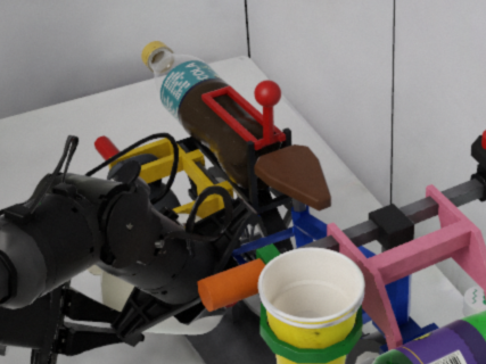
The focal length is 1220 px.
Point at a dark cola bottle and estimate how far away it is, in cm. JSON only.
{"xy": [181, 91], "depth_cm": 119.3}
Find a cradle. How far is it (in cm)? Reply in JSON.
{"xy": [388, 270], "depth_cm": 91.0}
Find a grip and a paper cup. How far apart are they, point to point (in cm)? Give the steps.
Grip: pixel (231, 292), depth ≈ 88.5 cm
Paper cup: pixel (295, 284), depth ≈ 89.5 cm
Difference across the image ≈ 4.6 cm
Depth difference = 89.5 - 88.5 = 1.0 cm
Total distance = √(difference across the image² + depth difference²) = √(4.6² + 1.0²) = 4.7 cm
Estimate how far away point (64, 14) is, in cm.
155.7
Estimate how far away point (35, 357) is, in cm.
108.7
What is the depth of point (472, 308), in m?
1.005
